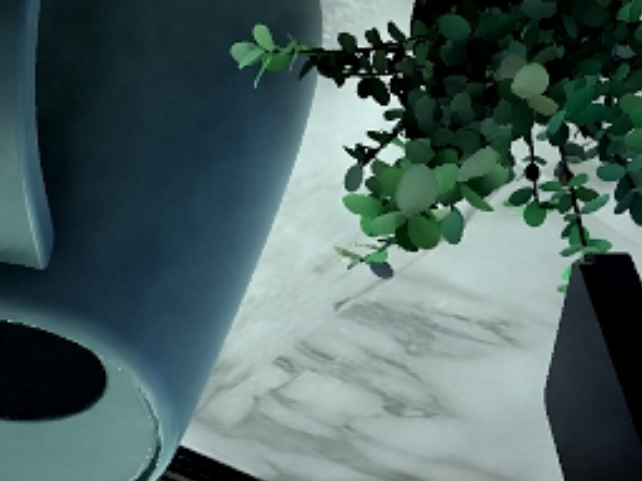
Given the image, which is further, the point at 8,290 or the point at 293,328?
the point at 293,328

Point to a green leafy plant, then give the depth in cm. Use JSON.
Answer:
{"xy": [540, 23], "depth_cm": 23.9}

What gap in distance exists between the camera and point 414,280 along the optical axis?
19.44 inches

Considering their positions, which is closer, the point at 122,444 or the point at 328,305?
the point at 122,444

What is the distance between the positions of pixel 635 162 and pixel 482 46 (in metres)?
0.053

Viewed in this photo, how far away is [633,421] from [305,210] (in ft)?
1.137

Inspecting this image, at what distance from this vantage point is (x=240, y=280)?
0.934 ft

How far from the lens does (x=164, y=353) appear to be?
0.808 feet

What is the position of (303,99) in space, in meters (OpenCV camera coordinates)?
(-0.006, -0.046, 0.325)

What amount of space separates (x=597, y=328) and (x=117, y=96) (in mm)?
163

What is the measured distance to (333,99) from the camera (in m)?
0.407

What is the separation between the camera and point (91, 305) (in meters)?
0.234

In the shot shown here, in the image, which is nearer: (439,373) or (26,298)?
(26,298)

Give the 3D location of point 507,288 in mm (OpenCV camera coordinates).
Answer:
(90, 23, 494)

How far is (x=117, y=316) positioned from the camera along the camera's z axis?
0.237 m

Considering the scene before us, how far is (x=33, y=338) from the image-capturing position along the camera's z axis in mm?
332

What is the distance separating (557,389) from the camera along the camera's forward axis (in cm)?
15.0

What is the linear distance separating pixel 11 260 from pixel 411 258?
0.275 m
